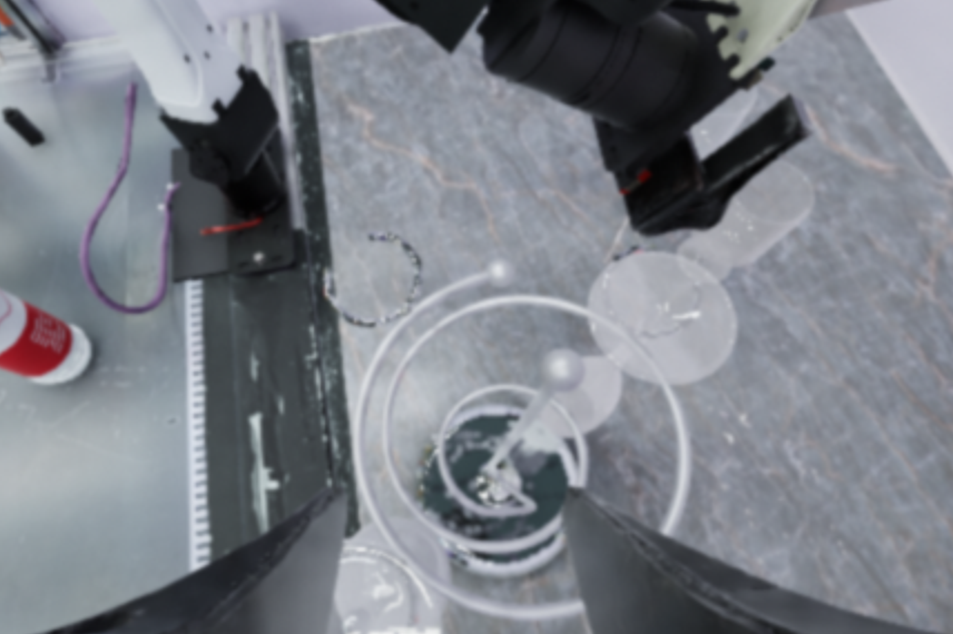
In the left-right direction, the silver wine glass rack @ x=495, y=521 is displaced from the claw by 45 millimeters to the right.
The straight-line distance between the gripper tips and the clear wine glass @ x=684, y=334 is 152 millimeters.
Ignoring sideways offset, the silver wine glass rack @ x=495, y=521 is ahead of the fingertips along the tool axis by 137 millimeters.
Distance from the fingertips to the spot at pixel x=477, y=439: 300 millimeters.
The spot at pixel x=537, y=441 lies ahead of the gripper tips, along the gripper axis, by 195 millimeters.
